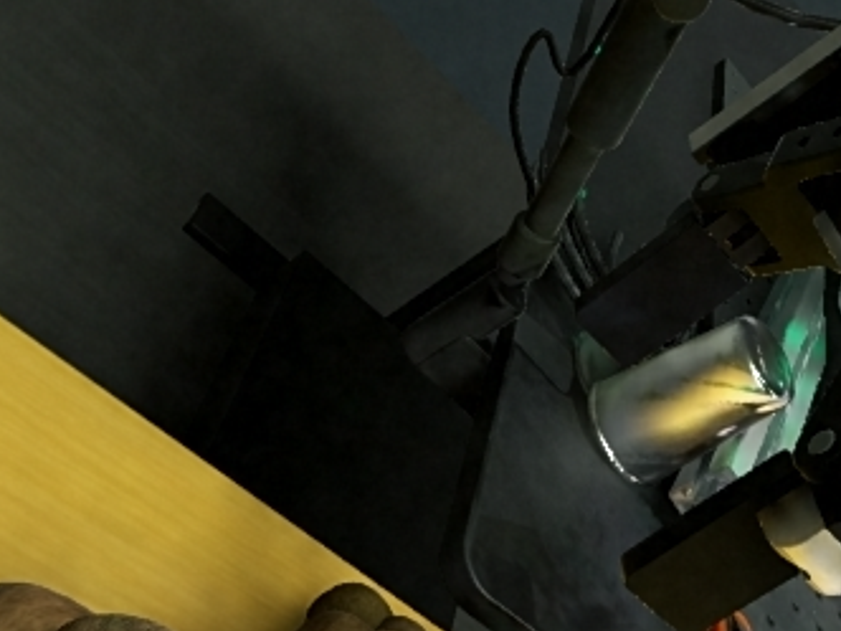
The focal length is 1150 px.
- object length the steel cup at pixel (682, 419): 104 millimeters
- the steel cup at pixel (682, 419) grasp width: 55 millimeters
